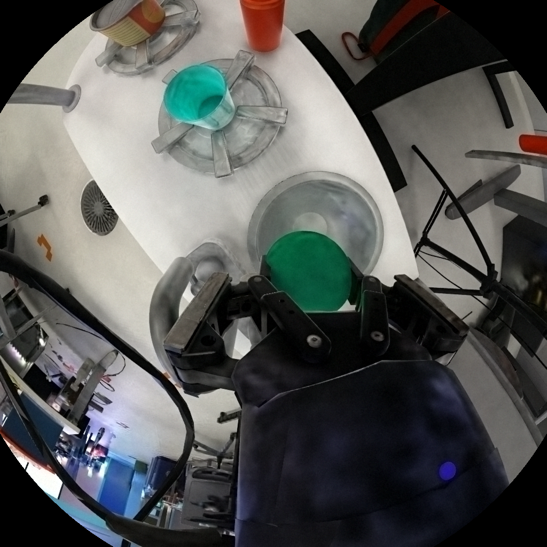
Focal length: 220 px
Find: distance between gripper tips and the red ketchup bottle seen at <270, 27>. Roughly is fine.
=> Close to 9 in.
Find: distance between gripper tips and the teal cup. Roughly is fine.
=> Close to 7 in.
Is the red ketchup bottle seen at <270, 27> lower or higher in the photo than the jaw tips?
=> In the photo, the red ketchup bottle seen at <270, 27> appears higher than the jaw tips.
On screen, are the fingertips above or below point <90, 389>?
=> The fingertips appear above point <90, 389> in the photo.
